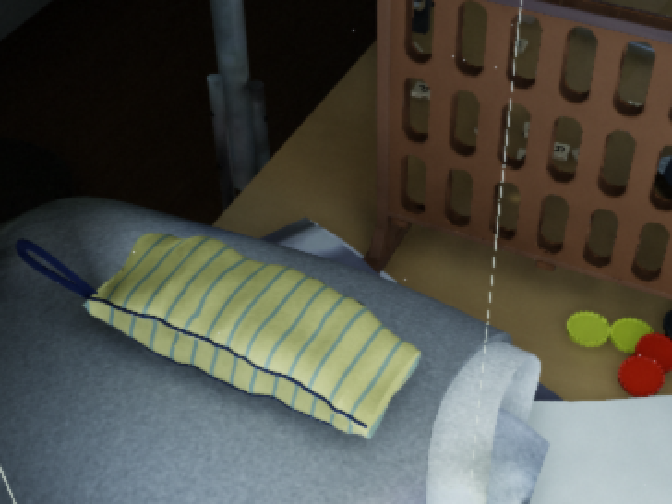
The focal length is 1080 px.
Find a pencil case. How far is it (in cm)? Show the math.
Pixel: (329, 331)
Endpoints: (189, 367), (238, 252)
Size in the image = sqrt((238 - 189)^2 + (367 - 252)^2) = 125 px
True size: about 7.2 cm
Depth = focal length * true size / size in the image = 1080 * 7.2 / 125 = 62.2 cm
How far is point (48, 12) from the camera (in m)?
2.461
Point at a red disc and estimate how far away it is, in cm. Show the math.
Pixel: (647, 370)
Endpoints: (618, 375), (664, 375)
Size in the image = 664 - 618 = 46 px
True size: about 3.1 cm
Depth = focal length * true size / size in the image = 1080 * 3.1 / 46 = 72.8 cm
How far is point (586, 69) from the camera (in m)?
1.024
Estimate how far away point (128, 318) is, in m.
0.613
